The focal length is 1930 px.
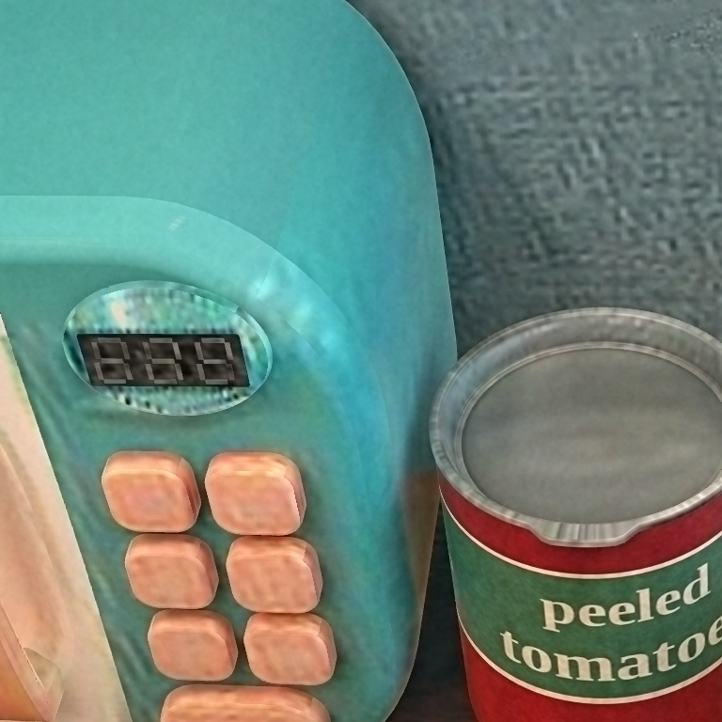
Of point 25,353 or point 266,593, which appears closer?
point 25,353

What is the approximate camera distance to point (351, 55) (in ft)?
1.304

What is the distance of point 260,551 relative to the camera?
0.376 m

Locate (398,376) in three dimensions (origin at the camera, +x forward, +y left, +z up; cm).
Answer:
(38.1, -0.7, -0.3)

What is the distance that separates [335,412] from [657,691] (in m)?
0.097

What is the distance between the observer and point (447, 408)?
0.396m

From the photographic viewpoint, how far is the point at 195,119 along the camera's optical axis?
36.0cm

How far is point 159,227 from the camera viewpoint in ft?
1.109

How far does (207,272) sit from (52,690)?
0.122 m

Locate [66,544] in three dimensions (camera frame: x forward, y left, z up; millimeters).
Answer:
(389, 60, -37)

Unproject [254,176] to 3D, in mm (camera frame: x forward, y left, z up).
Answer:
(355, 20, 34)

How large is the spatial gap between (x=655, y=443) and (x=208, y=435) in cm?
9.1

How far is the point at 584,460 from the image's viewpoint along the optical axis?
1.267ft

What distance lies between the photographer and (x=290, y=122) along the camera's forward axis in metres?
0.370

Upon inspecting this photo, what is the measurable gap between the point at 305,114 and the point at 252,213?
1.41 inches

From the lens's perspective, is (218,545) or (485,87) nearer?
(218,545)

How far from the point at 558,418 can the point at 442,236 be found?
66 mm

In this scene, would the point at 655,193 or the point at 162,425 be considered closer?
the point at 162,425

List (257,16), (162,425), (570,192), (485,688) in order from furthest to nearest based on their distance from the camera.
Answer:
1. (570,192)
2. (485,688)
3. (257,16)
4. (162,425)

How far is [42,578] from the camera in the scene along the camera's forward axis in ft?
1.326

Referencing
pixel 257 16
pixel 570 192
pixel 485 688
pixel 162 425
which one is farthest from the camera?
pixel 570 192

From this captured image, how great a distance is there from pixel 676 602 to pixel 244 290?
11.0 centimetres

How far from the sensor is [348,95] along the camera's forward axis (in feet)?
1.276
